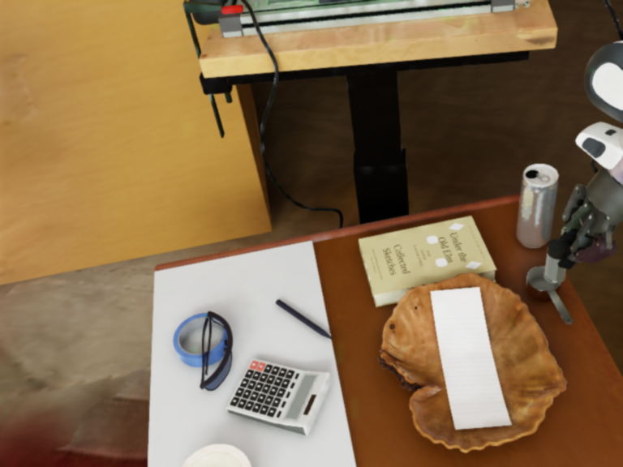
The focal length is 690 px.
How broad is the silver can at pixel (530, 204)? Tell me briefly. Around 2.2 in across.
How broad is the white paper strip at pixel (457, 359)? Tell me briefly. Around 3.1 in across.
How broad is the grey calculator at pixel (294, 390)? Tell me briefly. Around 3.8 in across.
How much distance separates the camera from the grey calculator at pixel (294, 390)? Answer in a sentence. Its depth is about 40.9 in.
